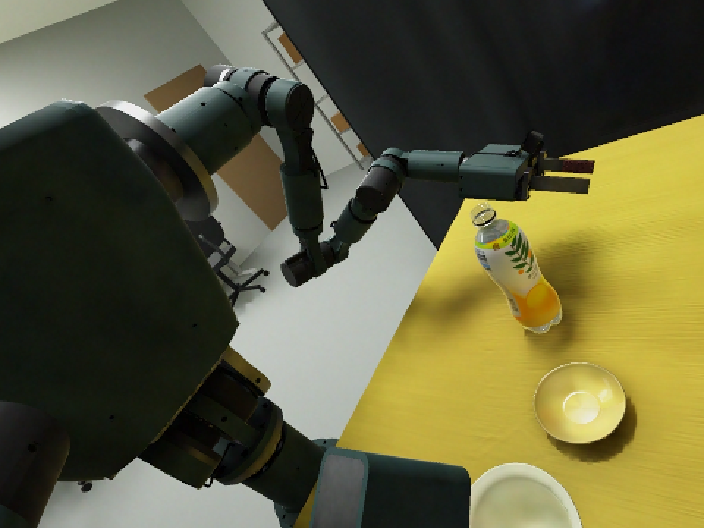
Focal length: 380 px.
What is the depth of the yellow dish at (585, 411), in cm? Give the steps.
Real size: about 9.3 cm
Opposite edges: (579, 362), (579, 444)
Size in the image = 444 - 362 = 82 px
Distance from the camera = focal length * real size / size in the image = 380 * 9.3 / 82 = 43.1 cm
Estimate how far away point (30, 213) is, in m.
0.325
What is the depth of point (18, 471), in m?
0.141
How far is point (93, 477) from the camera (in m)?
0.385
